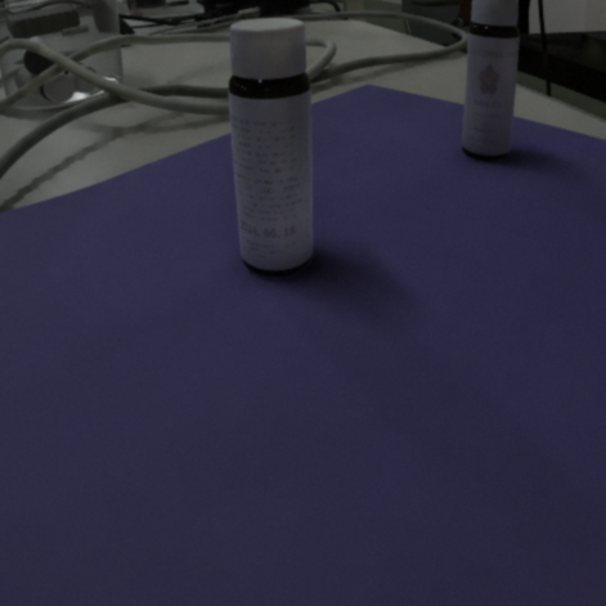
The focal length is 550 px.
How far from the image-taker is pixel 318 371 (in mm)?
141

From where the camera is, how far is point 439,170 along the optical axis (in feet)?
0.77

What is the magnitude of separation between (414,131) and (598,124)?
124mm

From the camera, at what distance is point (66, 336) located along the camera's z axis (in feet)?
0.50

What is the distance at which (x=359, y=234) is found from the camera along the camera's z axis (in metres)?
0.19

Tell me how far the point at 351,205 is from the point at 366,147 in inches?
2.48

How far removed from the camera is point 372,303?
0.16m

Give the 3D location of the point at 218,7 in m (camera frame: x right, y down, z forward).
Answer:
(-0.119, -0.403, 0.672)

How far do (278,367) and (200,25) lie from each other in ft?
2.01

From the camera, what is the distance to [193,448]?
0.398ft

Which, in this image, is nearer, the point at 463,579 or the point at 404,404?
the point at 463,579

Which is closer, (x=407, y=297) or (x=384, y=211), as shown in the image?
(x=407, y=297)

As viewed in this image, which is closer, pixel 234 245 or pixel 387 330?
pixel 387 330

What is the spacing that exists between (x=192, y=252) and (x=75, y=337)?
5.4 cm

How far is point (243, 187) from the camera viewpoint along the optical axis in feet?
0.52

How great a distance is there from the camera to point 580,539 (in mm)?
95

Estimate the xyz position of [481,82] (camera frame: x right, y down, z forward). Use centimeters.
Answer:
(8.0, -9.4, 21.9)
